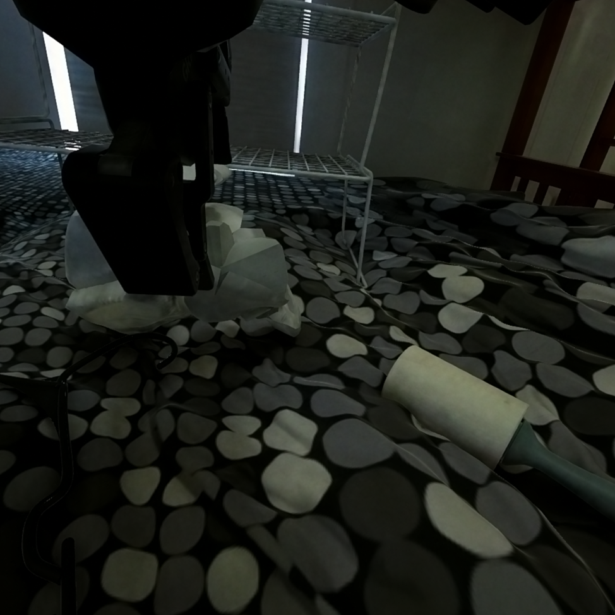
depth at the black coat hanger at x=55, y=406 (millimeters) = 269
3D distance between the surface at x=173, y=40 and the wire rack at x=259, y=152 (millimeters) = 609
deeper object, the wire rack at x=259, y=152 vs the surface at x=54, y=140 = wire rack at x=259, y=152
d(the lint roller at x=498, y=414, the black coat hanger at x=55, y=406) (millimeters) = 323
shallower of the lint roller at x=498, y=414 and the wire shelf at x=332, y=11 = lint roller
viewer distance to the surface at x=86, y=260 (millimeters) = 283
